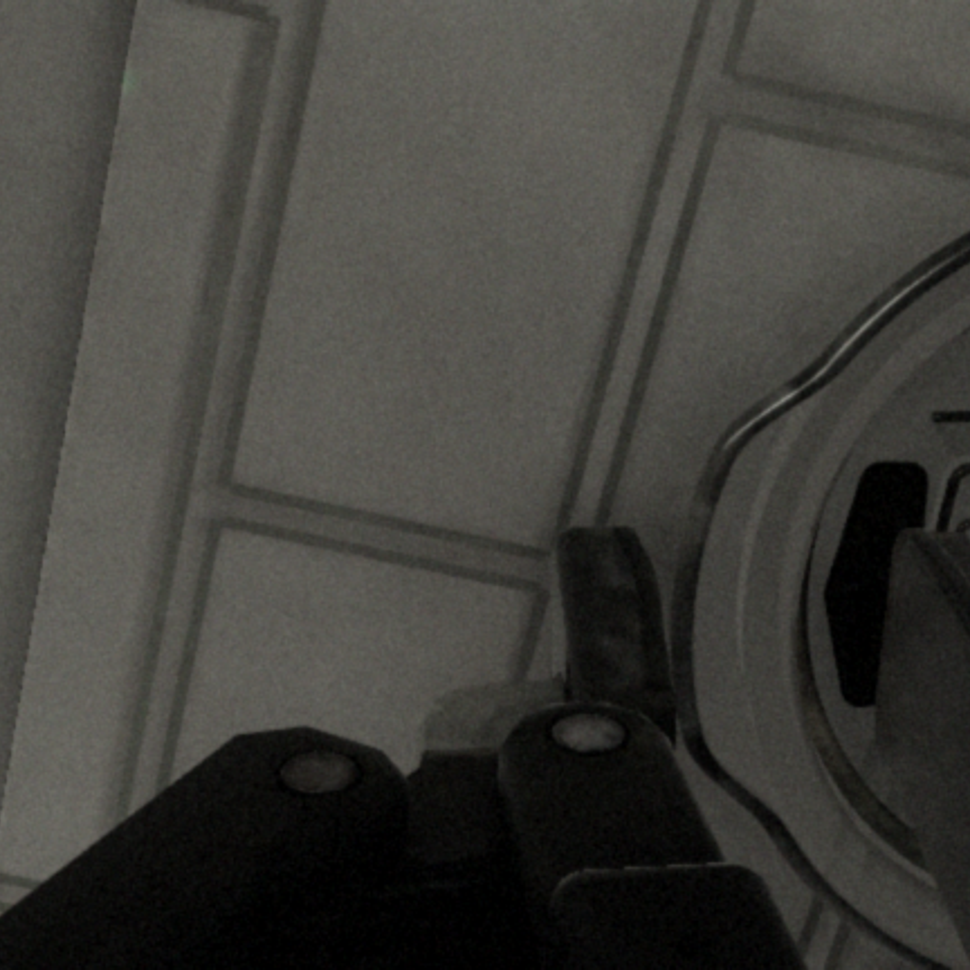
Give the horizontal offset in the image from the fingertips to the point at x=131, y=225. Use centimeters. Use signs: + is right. -5.8
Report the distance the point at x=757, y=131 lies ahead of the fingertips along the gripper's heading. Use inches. 0.5
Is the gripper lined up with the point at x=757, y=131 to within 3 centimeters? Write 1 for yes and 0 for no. 0
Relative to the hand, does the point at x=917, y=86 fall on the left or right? right
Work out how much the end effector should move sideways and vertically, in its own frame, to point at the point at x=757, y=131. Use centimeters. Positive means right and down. (-0.1, -4.2)
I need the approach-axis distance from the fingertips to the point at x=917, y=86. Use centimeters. 1.4
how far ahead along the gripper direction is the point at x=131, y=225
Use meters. 0.014
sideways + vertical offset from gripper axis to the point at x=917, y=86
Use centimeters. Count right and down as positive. (1.3, -4.7)
